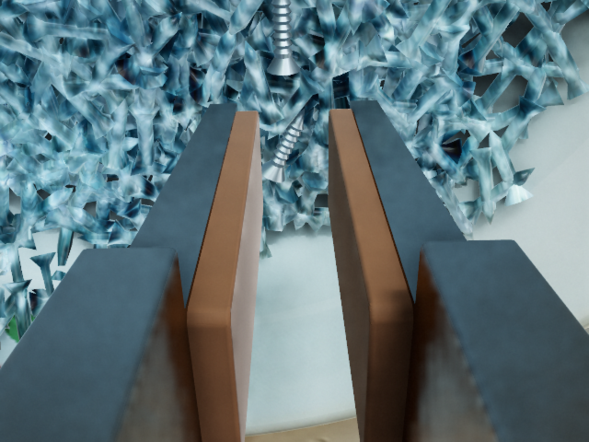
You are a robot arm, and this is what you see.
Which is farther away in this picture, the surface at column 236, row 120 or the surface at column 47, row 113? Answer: surface at column 47, row 113
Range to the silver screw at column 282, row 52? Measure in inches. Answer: 3.7
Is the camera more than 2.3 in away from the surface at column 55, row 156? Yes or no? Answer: Yes.
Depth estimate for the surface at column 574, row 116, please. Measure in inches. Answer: 3.8
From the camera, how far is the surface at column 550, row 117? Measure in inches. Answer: 3.9
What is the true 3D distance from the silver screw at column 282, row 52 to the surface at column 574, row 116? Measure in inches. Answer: 1.9
